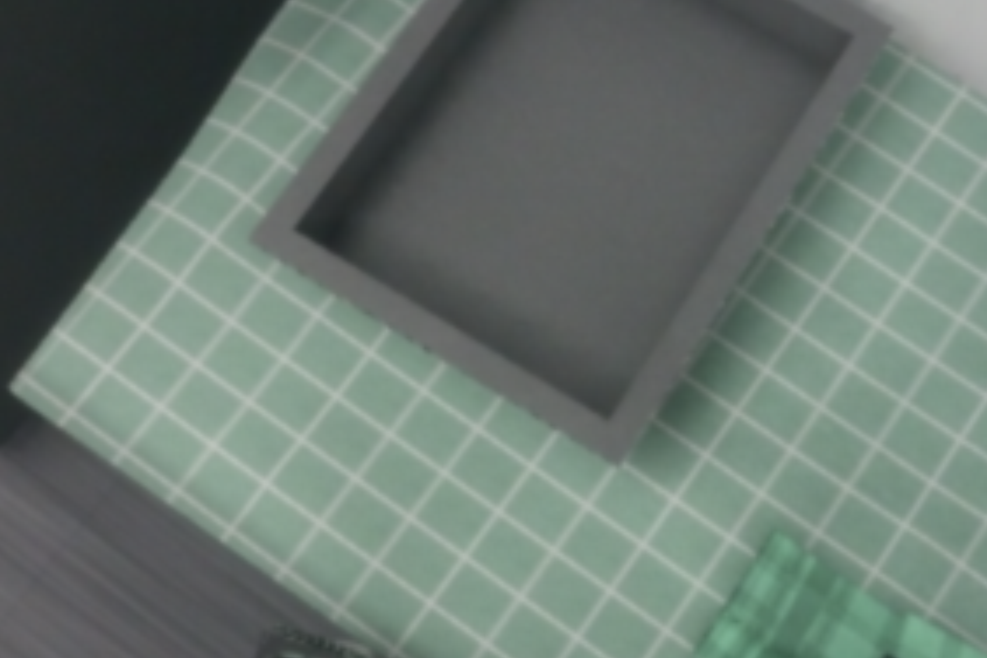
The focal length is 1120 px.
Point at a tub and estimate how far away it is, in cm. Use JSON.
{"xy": [596, 29], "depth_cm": 85.3}
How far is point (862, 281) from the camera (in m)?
0.823
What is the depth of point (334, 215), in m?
0.801
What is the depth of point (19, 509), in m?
1.508
